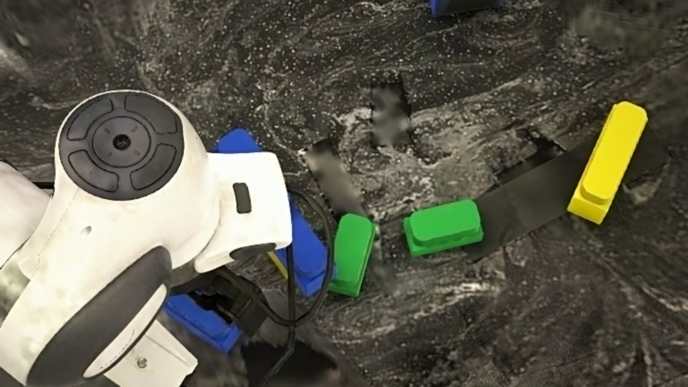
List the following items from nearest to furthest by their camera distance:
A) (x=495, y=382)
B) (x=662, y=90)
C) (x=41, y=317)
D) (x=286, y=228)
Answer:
1. (x=41, y=317)
2. (x=286, y=228)
3. (x=495, y=382)
4. (x=662, y=90)

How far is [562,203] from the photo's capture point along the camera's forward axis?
1196 mm

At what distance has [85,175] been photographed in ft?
2.449

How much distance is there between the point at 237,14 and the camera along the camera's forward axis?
4.118ft

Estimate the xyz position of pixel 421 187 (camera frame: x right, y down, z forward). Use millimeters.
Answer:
(68, -5, 1201)

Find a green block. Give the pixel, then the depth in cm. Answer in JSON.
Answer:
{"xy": [439, 236], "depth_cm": 114.8}

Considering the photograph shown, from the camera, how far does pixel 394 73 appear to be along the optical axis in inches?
48.64

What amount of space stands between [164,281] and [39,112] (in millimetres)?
475

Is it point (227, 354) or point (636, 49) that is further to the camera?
point (636, 49)

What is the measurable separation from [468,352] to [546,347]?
6.7 cm

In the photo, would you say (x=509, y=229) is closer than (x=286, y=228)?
No

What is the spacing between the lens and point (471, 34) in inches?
49.11

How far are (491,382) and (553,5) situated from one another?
0.355 m

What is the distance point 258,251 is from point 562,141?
403mm

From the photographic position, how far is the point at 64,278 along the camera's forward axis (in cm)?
75.9

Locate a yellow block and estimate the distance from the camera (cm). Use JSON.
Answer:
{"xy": [611, 153], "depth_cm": 115.0}

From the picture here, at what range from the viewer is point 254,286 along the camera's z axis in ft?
3.212

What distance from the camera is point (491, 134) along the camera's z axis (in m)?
1.216

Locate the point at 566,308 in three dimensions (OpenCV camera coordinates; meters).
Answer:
(0.190, 0.098, 1.166)
